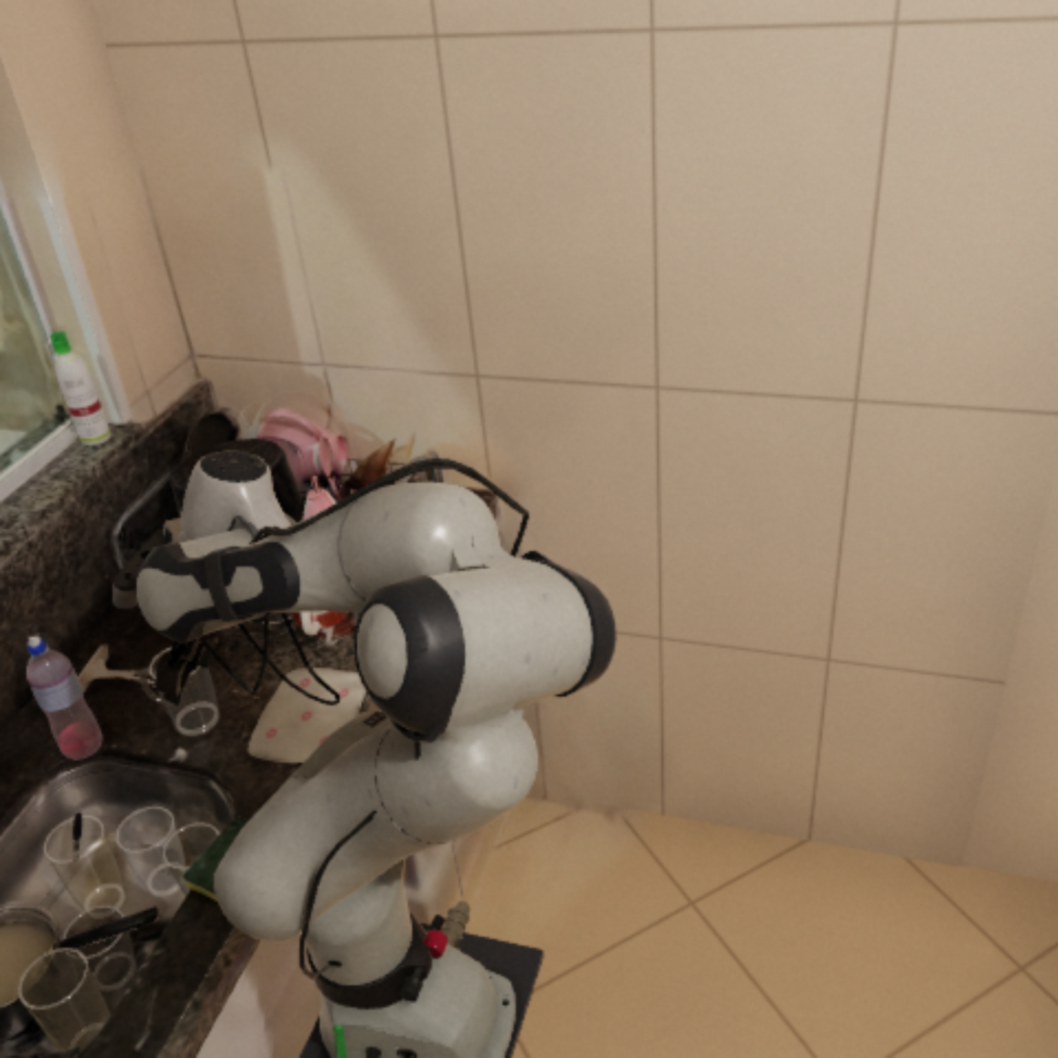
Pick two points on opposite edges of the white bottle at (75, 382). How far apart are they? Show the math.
Real size ≈ 20.5 cm
Edge pixels: (57, 330), (98, 445)
Size in the image = √((98 - 57)² + (445 - 330)²) = 122 px
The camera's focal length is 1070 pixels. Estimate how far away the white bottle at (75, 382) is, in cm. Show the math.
Depth = focal length × real size / size in the image = 1070 × 20.5 / 122 = 179.8 cm
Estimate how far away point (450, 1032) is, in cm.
113.0
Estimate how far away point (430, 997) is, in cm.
113.7
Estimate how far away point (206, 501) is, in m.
1.112
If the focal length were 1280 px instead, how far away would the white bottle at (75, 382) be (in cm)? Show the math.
Depth = focal length × real size / size in the image = 1280 × 20.5 / 122 = 215.1 cm
